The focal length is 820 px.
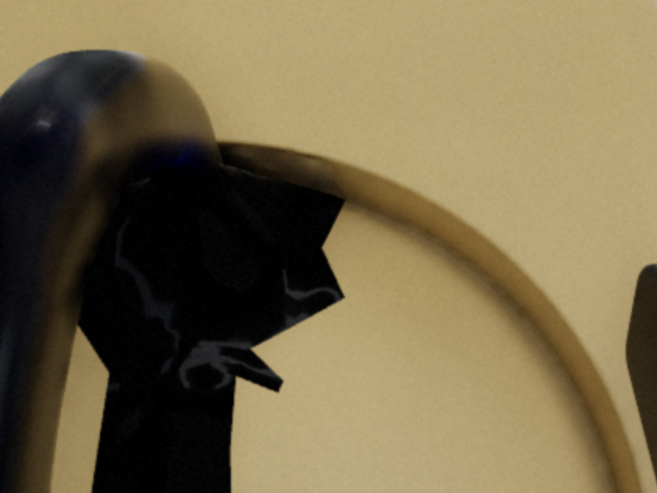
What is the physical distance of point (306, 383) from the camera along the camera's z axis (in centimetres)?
11.3

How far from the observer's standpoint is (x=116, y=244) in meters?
0.12

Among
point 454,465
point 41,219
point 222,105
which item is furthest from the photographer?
point 222,105

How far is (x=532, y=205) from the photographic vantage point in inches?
4.62

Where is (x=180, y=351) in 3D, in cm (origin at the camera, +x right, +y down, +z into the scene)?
(-2.0, 1.4, 11.3)

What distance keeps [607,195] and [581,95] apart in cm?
1.9

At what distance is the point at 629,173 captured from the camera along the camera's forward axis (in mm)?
120

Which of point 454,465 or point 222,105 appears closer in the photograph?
point 454,465

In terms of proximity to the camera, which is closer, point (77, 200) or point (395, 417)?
point (77, 200)

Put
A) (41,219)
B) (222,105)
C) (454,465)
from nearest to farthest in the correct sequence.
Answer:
1. (41,219)
2. (454,465)
3. (222,105)

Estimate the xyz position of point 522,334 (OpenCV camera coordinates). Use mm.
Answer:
(28, 13, 116)

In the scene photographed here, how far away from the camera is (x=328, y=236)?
0.411ft

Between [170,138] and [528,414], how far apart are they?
59mm

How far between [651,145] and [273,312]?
6.2 cm

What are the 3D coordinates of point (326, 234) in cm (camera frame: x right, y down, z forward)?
(0.0, -0.2, 12.5)

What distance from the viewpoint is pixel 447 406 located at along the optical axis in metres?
0.11

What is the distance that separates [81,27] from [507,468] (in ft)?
0.32

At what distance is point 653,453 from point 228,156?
7.9cm

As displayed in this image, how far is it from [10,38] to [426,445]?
0.09 meters

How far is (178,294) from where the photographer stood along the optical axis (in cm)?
11.6

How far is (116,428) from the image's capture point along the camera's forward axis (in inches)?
4.29

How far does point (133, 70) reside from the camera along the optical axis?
80 millimetres
